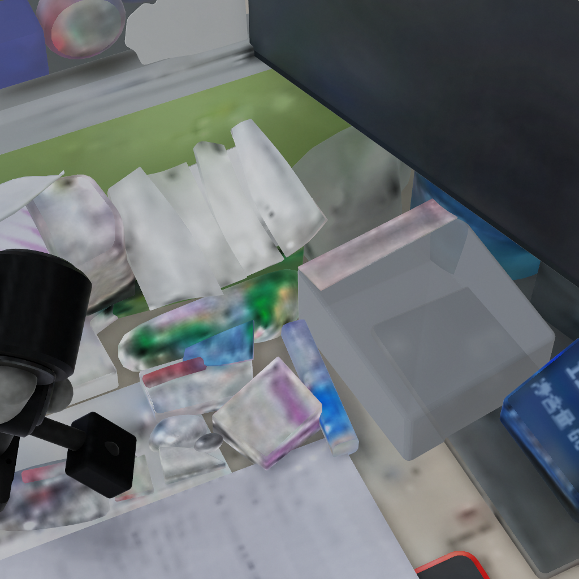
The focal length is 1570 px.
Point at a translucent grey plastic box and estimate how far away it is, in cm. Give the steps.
Position in the image: (465, 344)
Endpoints: (356, 237), (491, 411)
Apparent size = √((491 − 356)² + (411 − 237)²) = 220 px
Physical size ≈ 15.8 cm
Depth = focal length × physical size ÷ apparent size = 1570 × 15.8 ÷ 220 = 112.8 cm
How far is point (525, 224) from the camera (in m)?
1.007
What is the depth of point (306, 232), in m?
1.126
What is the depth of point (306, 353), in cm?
112.5
